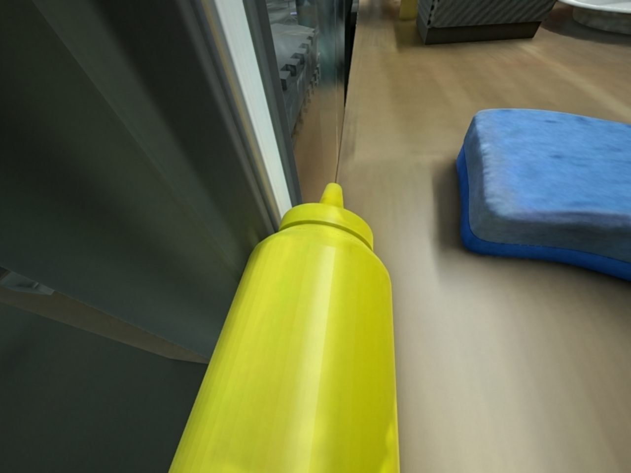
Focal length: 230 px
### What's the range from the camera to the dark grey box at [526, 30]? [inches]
roughly 8.9 inches

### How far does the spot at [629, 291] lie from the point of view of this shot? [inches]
roughly 2.8 inches

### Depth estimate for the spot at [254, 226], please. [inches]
roughly 2.6 inches

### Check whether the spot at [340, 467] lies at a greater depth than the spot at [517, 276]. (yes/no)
no

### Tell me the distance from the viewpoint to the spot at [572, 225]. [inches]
roughly 2.5 inches

